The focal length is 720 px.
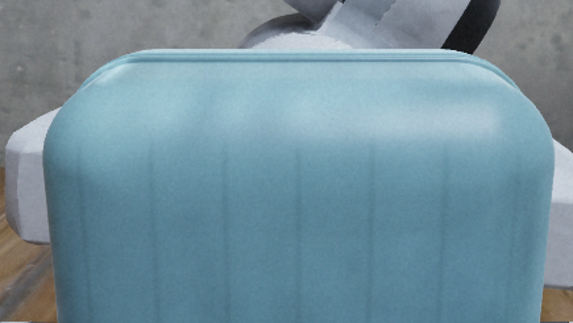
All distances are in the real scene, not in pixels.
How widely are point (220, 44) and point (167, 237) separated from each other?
2.627 ft

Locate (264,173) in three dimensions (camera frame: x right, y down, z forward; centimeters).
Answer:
(-0.3, 0.2, 9.3)

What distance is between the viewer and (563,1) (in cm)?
84.1

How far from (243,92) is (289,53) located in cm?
2.3

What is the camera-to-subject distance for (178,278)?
3.79 inches

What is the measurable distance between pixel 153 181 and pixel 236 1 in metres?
0.797

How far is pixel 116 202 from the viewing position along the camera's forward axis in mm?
94

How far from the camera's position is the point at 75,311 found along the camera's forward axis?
3.95 inches

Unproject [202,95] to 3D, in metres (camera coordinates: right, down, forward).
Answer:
(-0.011, -0.009, 0.097)

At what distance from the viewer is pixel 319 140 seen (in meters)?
0.093

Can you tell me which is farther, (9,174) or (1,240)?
(1,240)

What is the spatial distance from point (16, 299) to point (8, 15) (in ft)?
1.475

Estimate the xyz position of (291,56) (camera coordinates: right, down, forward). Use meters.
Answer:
(0.001, -0.017, 0.115)

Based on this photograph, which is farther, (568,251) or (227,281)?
(568,251)

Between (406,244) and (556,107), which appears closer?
(406,244)

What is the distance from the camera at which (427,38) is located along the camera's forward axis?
34.5 cm

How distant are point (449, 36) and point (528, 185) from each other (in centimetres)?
26.3

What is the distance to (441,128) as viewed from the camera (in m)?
0.093

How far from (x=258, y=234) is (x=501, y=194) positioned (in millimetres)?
32

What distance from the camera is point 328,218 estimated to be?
94 mm

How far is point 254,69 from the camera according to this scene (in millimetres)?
109

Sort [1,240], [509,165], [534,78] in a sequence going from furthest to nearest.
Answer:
[534,78] > [1,240] > [509,165]

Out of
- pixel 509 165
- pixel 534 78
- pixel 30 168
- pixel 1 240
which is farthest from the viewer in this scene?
pixel 534 78
